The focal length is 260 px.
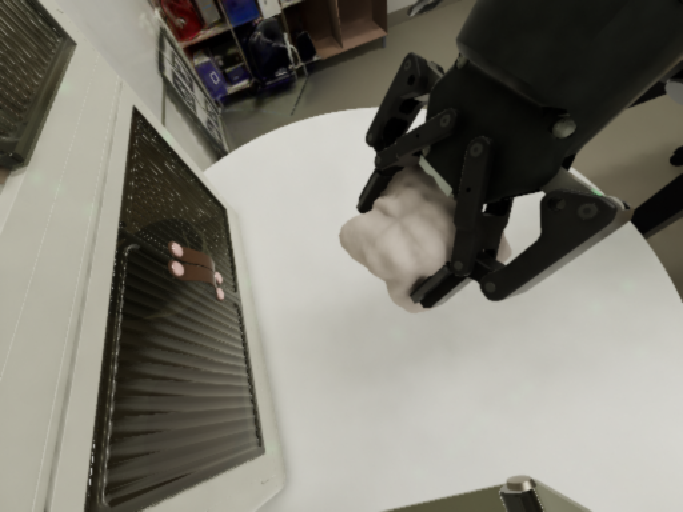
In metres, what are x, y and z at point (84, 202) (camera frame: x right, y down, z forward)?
(-0.194, -0.041, 0.196)

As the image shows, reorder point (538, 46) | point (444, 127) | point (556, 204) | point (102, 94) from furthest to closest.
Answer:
point (102, 94)
point (444, 127)
point (556, 204)
point (538, 46)

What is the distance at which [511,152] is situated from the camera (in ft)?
0.377

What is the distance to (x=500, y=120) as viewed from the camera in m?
0.118

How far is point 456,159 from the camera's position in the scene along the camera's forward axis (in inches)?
5.39

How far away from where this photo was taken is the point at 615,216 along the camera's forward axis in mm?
89

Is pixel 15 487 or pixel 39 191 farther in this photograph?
pixel 39 191

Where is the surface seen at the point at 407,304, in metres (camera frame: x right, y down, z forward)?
(0.047, 0.035, 0.185)

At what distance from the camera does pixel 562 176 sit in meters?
0.106

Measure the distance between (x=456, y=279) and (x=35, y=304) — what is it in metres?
0.231

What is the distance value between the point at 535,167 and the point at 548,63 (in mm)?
37

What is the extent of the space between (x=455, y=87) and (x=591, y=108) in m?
0.062

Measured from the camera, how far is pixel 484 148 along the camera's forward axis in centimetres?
11.8

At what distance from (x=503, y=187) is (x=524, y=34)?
5.5cm

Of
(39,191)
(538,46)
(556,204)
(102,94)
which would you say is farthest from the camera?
(102,94)

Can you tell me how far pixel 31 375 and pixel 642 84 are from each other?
0.283 meters

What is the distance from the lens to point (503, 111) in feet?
0.382

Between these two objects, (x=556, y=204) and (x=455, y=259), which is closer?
(x=556, y=204)

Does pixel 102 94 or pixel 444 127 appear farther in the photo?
pixel 102 94

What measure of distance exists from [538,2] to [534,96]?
0.027 meters

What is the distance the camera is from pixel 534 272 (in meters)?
0.109

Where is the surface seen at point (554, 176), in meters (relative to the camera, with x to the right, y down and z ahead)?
(0.088, -0.033, 0.108)

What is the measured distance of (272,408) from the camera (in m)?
0.357
